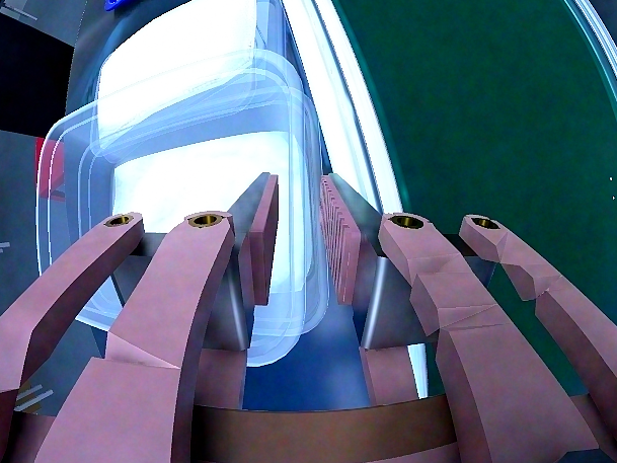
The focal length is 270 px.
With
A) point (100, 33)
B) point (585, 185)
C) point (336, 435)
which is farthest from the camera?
point (100, 33)

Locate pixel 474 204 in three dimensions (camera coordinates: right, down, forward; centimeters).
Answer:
(12.4, -2.0, 17.5)

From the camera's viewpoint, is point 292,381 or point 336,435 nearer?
point 336,435

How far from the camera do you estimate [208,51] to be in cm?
17.2

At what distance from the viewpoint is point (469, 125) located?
0.564ft

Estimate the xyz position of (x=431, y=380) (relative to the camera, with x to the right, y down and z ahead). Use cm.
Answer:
(10.3, 12.4, 18.7)

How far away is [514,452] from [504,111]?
0.240 metres

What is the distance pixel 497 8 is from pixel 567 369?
36.6cm

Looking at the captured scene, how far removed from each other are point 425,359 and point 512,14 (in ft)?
1.087

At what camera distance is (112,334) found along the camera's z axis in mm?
19

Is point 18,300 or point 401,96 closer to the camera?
point 18,300

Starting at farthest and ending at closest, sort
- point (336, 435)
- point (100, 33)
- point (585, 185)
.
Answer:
1. point (100, 33)
2. point (585, 185)
3. point (336, 435)

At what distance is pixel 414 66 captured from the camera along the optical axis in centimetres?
17.6

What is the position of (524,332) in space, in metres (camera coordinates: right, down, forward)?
(0.186, 0.087, 0.171)

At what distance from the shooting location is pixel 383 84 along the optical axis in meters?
0.182

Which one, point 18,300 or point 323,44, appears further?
point 323,44

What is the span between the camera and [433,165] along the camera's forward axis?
0.589 feet

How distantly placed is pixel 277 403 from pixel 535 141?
1.036 feet

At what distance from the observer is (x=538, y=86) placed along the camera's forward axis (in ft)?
0.509

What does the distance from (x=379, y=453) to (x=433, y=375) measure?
222mm

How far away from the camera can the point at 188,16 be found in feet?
0.572

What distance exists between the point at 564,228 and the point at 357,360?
212 mm

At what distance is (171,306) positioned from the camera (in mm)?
23
